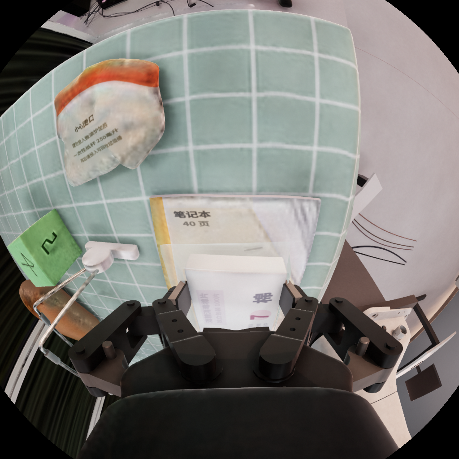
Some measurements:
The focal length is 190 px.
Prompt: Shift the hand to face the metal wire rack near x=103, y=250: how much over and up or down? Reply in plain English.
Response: You'd go 5.4 inches to the left and 1.0 inches up.

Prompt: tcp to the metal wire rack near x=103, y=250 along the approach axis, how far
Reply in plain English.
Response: I'd say 0.8 inches.

